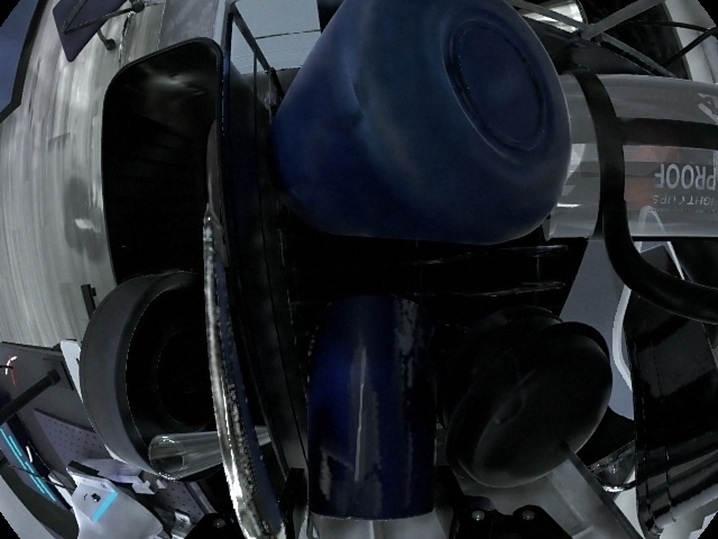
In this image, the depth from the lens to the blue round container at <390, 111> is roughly 5.2 centimetres.
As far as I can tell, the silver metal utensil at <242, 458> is 5.6 centimetres from the camera.
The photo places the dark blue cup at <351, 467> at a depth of 10.3 centimetres.
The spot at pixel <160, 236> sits 13.8 centimetres from the camera.
